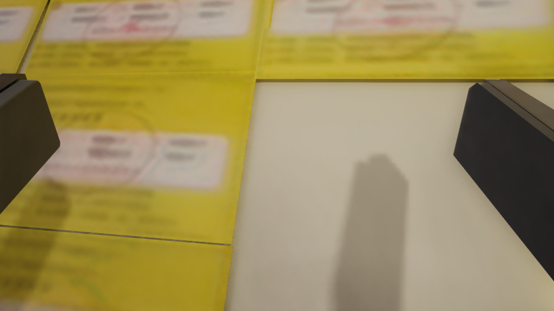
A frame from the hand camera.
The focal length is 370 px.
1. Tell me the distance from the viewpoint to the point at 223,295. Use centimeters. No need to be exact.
The camera is 10 centimeters from the point at 223,295.
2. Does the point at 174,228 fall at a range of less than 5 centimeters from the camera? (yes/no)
no
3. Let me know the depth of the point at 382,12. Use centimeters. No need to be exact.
12 centimeters, roughly.
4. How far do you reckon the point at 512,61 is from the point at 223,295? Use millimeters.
~102 millimeters
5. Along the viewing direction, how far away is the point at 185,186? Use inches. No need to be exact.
The camera is 4 inches from the point at 185,186.
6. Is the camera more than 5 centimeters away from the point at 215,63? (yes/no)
yes
